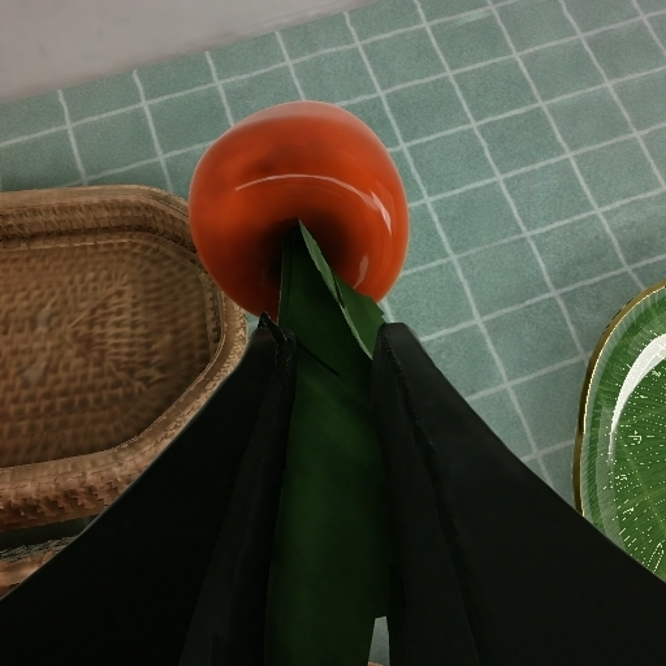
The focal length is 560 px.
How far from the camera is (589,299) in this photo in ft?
1.048

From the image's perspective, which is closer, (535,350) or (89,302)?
(89,302)

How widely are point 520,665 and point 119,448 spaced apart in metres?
0.190

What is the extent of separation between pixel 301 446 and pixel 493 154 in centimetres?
31.8

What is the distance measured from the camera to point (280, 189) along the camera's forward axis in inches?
3.49

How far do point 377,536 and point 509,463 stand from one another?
2.0 centimetres

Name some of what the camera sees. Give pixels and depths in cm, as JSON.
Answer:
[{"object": "red carrot", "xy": [297, 190], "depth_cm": 8.9}]

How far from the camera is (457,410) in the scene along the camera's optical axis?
0.058 m

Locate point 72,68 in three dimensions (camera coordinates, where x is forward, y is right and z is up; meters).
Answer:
(0.351, -0.164, 0.167)

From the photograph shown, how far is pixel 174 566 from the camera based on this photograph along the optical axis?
0.038 m

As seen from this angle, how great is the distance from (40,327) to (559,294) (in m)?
0.275

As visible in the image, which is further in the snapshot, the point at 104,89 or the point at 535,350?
the point at 104,89

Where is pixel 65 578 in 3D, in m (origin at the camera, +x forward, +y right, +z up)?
(0.037, -0.018, -0.016)

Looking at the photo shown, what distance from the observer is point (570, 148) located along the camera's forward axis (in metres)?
0.345

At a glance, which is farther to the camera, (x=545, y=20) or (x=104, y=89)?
(x=545, y=20)

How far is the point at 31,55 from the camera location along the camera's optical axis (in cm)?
33.2

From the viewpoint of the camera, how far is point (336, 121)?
0.094 metres

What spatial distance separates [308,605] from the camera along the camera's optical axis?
0.185 feet
